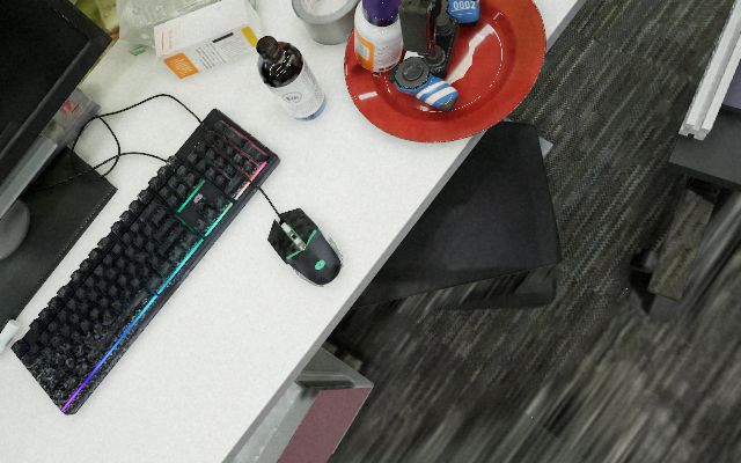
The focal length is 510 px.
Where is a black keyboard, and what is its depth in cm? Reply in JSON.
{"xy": [160, 249], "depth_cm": 68.0}
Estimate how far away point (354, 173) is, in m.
0.672
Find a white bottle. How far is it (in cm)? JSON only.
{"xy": [380, 52], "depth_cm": 64.1}
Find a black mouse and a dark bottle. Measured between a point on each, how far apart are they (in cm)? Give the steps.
Black mouse: at (314, 245), depth ≈ 62.2 cm
Dark bottle: at (310, 98), depth ≈ 66.7 cm
Gap in the image plane ≈ 19.0 cm
Depth gap = 66.7 − 62.2 = 4.5 cm
Straight-line distance = √(gap in the image plane² + depth gap²) = √(19.0² + 4.5²) = 19.5 cm
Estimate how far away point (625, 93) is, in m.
1.357
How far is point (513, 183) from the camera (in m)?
1.262
